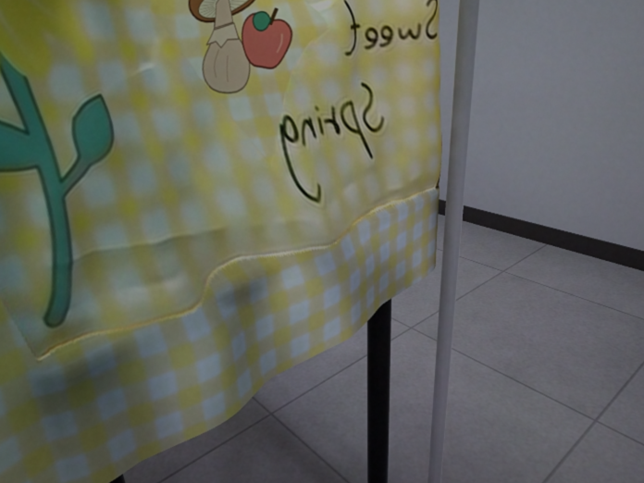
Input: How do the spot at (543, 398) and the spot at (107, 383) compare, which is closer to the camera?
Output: spot at (107, 383)
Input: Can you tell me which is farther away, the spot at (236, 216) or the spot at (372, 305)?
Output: spot at (372, 305)
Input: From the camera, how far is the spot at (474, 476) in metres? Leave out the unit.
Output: 1.130
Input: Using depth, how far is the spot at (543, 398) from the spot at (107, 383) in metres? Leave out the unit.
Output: 1.287
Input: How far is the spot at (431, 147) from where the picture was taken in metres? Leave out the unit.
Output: 0.654
